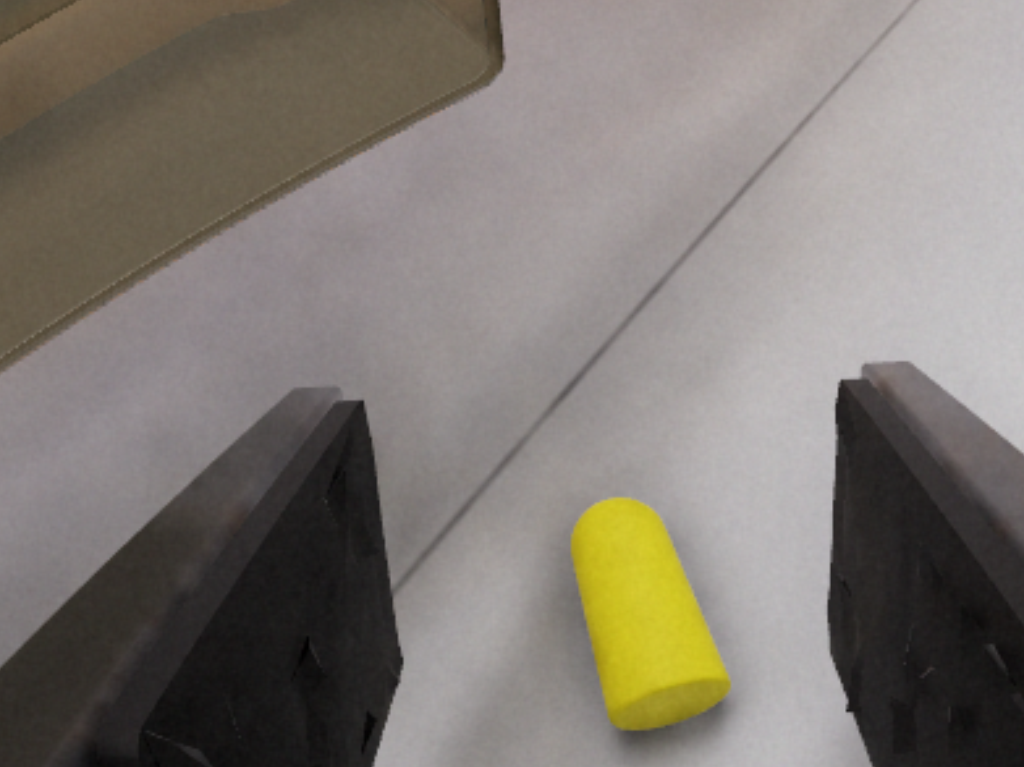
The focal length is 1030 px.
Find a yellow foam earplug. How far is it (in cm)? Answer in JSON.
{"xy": [635, 579], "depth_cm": 10.2}
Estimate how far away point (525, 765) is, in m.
0.102
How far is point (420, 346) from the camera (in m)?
0.130
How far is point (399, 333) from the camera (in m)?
0.131
